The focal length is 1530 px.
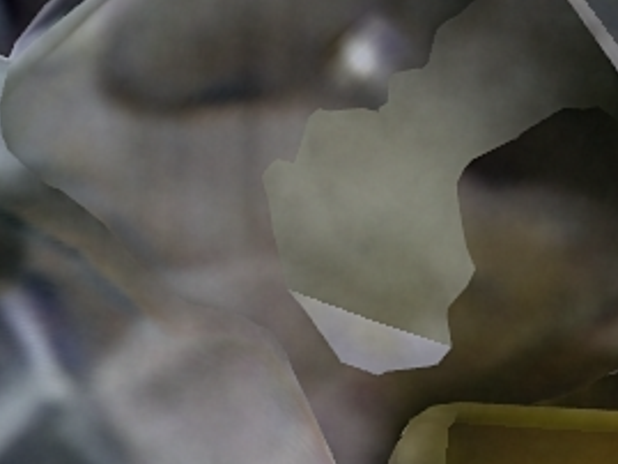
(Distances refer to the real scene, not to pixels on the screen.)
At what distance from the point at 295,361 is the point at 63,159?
0.170ft

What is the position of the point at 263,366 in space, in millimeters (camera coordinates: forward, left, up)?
(238, 7, -21)

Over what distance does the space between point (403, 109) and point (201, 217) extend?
0.131 feet

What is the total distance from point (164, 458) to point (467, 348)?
5.3 cm

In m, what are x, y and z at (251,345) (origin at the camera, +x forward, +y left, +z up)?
(0.240, 0.009, -0.018)

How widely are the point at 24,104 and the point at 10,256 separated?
0.111 feet

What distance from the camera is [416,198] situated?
0.829 feet

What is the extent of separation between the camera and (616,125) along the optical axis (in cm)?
26.2

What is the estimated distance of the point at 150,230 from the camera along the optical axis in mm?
247

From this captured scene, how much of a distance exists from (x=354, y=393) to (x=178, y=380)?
29mm

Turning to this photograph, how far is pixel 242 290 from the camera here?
0.24 meters

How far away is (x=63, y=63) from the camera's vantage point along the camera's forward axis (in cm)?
26.0

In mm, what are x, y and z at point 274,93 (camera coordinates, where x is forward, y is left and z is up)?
(253, 6, 23)

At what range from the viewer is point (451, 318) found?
247 mm

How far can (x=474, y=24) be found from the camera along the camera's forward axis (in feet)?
0.87

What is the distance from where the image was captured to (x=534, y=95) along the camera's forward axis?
0.26 meters

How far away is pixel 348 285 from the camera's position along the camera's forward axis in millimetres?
246

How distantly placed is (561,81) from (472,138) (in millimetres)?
18
